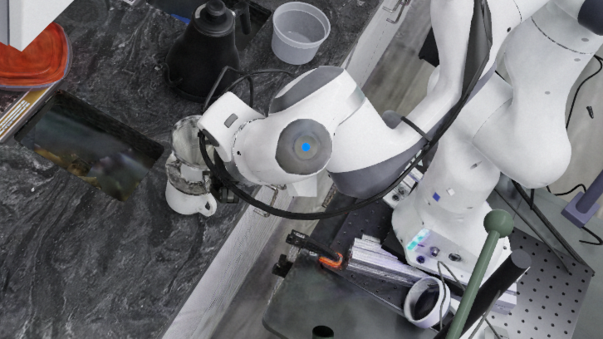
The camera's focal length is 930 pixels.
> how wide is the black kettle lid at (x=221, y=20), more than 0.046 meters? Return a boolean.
true
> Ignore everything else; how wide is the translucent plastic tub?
I'd say 0.11 meters.
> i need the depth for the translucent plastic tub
1.95 meters.
